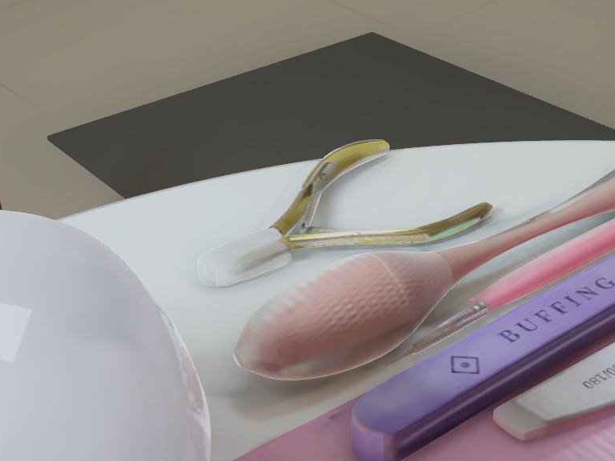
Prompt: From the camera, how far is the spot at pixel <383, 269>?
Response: 441 mm

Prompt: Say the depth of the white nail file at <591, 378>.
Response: 434 mm

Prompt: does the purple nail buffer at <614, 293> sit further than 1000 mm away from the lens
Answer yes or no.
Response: no

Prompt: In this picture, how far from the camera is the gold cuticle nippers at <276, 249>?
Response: 491 mm

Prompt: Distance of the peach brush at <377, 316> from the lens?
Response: 434 mm

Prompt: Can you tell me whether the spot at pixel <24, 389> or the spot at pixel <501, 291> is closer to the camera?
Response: the spot at pixel <24, 389>

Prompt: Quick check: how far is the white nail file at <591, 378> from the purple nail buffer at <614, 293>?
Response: 36 mm

